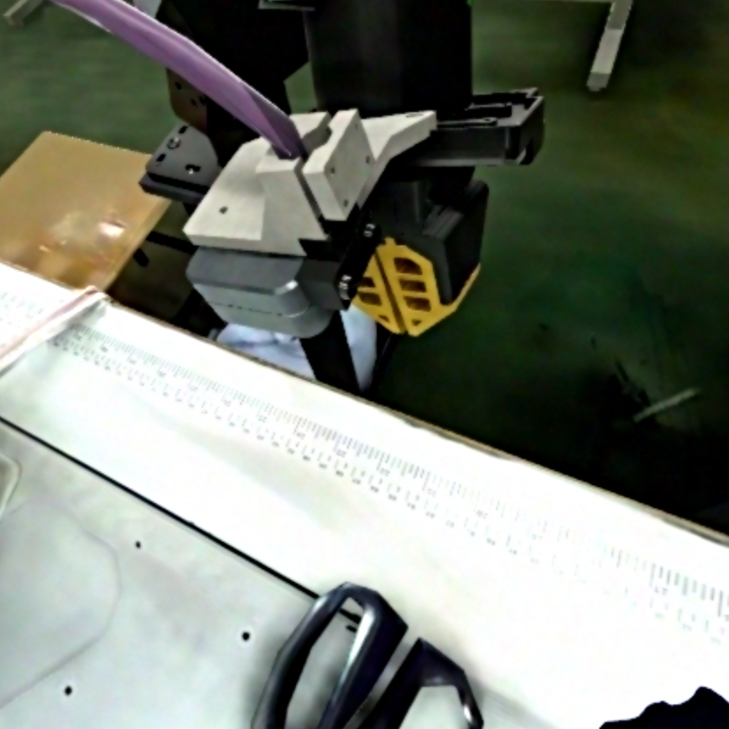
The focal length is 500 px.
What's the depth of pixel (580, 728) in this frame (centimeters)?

24.7 cm

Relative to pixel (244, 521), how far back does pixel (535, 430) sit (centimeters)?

80.6 cm

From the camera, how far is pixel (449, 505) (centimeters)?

28.5 cm

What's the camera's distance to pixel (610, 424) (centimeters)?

108.9 cm

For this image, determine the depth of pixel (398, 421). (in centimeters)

30.5 cm

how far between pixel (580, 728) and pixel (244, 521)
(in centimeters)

17.4 cm

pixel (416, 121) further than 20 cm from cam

Nope

